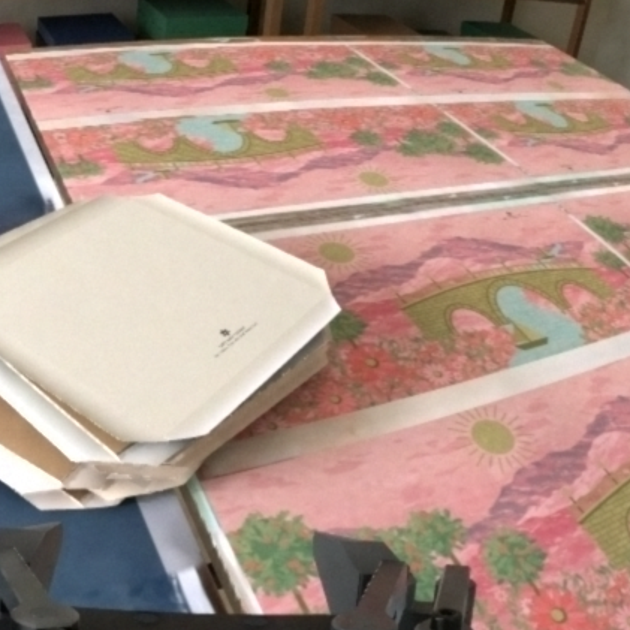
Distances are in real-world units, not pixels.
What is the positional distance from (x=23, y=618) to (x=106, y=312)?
388 mm

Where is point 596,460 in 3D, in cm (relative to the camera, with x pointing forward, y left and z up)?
(54.3, -20.7, -10.4)

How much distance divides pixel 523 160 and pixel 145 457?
69.4cm

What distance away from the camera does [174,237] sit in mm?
567

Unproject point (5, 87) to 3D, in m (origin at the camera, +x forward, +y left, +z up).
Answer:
(0.873, 0.372, 0.279)

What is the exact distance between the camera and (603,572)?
462 millimetres

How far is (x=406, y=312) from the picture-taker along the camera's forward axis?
0.643 m

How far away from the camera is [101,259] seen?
528 millimetres

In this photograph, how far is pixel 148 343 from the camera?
0.469 m

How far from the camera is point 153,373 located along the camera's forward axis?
1.473 feet

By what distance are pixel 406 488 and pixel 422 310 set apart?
196 mm

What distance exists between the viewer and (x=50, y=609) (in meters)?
0.116

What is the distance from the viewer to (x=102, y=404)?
42.1cm

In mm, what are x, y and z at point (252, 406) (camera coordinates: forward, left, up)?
(484, 38, -57)

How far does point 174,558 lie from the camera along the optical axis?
415mm
